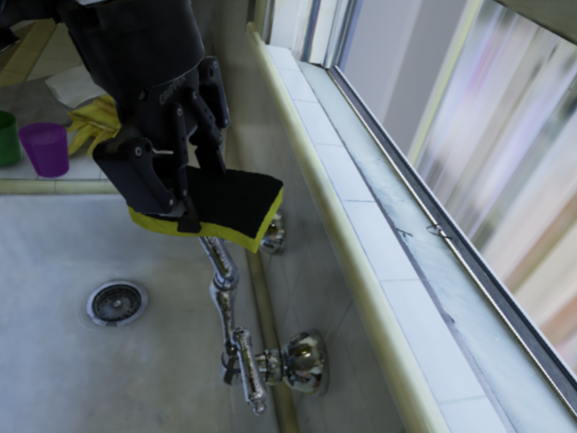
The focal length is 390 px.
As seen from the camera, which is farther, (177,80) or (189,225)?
(189,225)

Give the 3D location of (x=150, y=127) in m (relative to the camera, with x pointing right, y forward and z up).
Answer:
(-0.087, 0.245, 0.056)

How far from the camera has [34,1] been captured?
216 millimetres

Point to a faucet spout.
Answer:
(222, 278)

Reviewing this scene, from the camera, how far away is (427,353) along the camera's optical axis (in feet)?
0.95

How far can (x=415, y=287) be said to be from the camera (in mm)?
340

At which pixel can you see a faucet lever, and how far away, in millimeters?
(254,396), 319 millimeters

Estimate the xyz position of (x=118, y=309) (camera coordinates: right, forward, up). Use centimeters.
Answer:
(-34.5, 79.0, -18.8)

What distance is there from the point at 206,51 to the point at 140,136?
1.08m

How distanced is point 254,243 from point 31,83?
929 mm

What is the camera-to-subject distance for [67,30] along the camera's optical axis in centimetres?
125.5

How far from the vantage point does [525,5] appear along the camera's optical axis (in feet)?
0.80

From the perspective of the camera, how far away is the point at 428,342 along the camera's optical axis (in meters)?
0.30

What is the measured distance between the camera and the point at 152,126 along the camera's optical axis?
9.71 inches

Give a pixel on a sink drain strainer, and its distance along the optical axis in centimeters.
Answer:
(114, 301), 80.1 centimeters

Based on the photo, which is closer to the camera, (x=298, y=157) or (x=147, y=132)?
(x=147, y=132)

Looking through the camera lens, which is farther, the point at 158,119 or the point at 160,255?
the point at 160,255

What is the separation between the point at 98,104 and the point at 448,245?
2.591 ft

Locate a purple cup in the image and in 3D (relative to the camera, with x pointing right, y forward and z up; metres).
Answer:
(45, 153), at (-0.438, 0.699, 0.113)

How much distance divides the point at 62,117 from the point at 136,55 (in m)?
0.79

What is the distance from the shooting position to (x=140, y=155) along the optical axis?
9.13 inches
